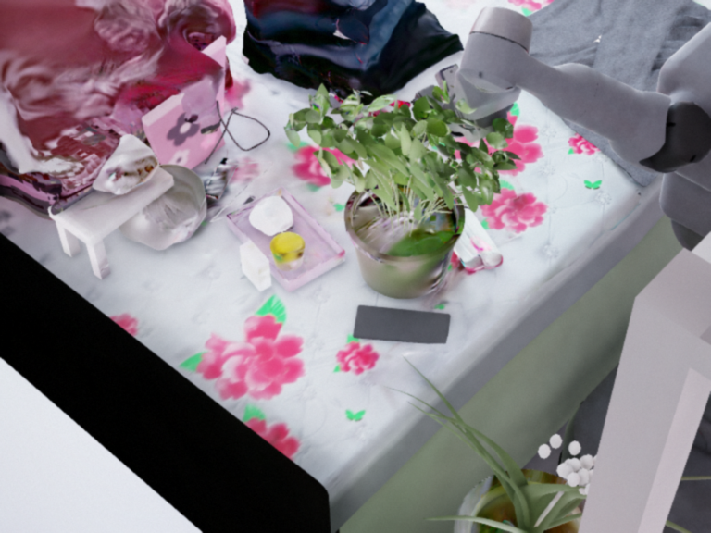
Say the depth of the point at <245, 497>. A rough figure will do. Answer: 2.7 m.
Based on this photo, what's the distance between the dark grey slab at <434, 333> and the leafy plant at <395, 216>? A rough figure will do. Answer: 0.2 m.
Checking: how far is the low stool at <99, 213> from the point at <110, 421>? A rough figure will do. Answer: 0.7 m.
Check whether the long-leaved plant at <505, 513> lies at a greater depth than the point at <640, 88>. Return a boolean. Answer: False
